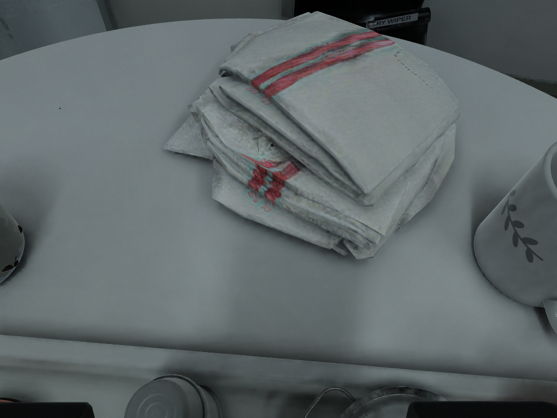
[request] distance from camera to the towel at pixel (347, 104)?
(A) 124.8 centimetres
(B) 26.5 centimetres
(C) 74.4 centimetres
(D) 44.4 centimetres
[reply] B
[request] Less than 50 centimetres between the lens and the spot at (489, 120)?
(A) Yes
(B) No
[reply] A
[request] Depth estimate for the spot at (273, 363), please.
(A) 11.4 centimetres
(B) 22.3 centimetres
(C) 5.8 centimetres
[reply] B
